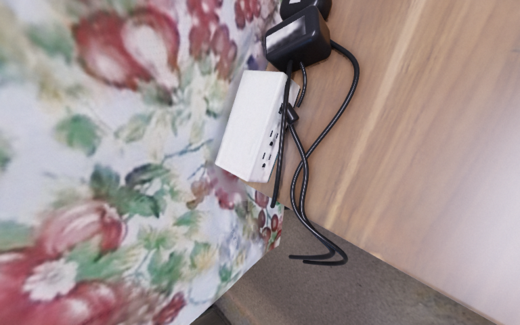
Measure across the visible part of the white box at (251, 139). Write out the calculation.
Real size ≈ 13.7 cm
Edges: (240, 177), (273, 71)
Size in the image = sqrt((273 - 240)^2 + (177 - 71)^2) = 111 px
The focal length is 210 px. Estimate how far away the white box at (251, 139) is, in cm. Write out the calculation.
Distance from the camera = focal length * real size / size in the image = 210 * 13.7 / 111 = 25.9 cm
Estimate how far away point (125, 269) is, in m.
0.222
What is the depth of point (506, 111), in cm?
17.1
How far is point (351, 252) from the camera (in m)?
1.017
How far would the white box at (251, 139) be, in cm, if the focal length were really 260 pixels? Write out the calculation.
Distance from the camera = focal length * real size / size in the image = 260 * 13.7 / 111 = 32.1 cm
